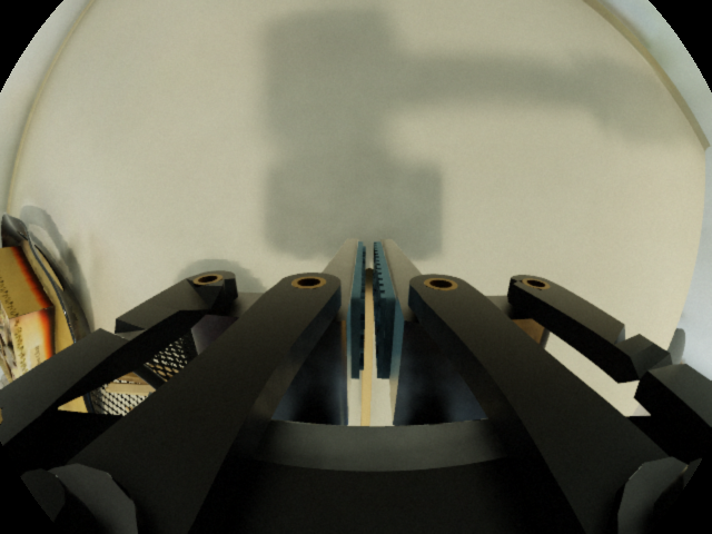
Prompt: distance camera the tray seen at x=68, y=305
Options: 15.1 cm | 5.0 cm | 10.5 cm | 7.3 cm
Response: 15.1 cm

Prompt: In the actual world, the surface at x=258, y=405 is how far from the surface at x=146, y=352, in cm?
Response: 2.1 cm

Prompt: Say how far the tray seen at x=68, y=305 is from the surface at x=117, y=387.
Options: 24.6 cm | 50.2 cm | 35.1 cm | 17.2 cm
Response: 17.2 cm

Prompt: Tell me: the surface at x=478, y=457 or the surface at x=117, y=387, which is nearer the camera?
Options: the surface at x=478, y=457 | the surface at x=117, y=387
Response: the surface at x=478, y=457

